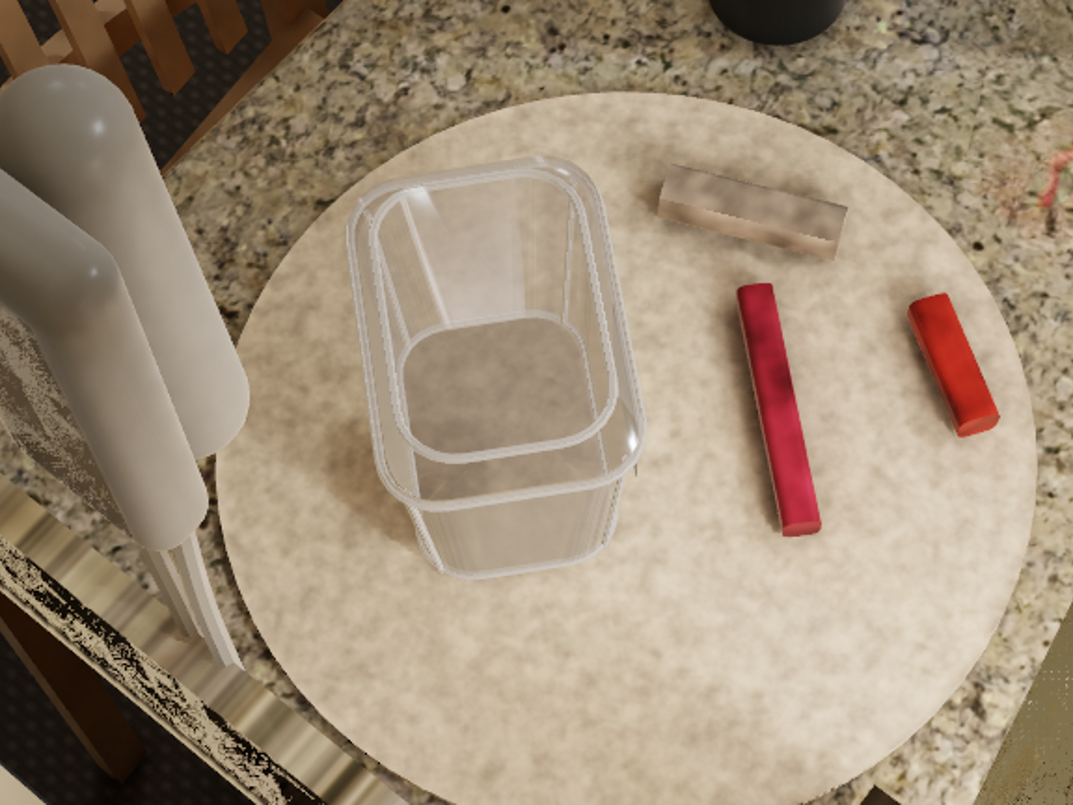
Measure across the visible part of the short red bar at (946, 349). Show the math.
Physical size ~ 6.9 cm
Edges: (925, 298), (981, 431)
Size in pixels = sqrt((981 - 925)**2 + (431 - 298)**2) = 144 px
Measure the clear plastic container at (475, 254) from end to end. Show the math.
Physical size ~ 18.7 cm
Edges: (468, 166), (530, 571)
Size in pixels = sqrt((530 - 468)**2 + (571 - 166)**2) = 410 px
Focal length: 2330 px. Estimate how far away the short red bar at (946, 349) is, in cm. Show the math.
Depth = focal length * physical size / size in pixels = 2330 * 6.9 / 144 = 111.6 cm
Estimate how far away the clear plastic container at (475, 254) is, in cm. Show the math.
Depth = focal length * physical size / size in pixels = 2330 * 18.7 / 410 = 106.3 cm
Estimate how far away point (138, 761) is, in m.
2.018
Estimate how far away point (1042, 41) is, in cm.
118.1
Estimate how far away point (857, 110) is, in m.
1.170
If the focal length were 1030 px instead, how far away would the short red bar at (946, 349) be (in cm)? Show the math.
Depth = focal length * physical size / size in pixels = 1030 * 6.9 / 144 = 49.4 cm
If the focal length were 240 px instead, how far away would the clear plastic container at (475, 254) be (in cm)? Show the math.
Depth = focal length * physical size / size in pixels = 240 * 18.7 / 410 = 10.9 cm
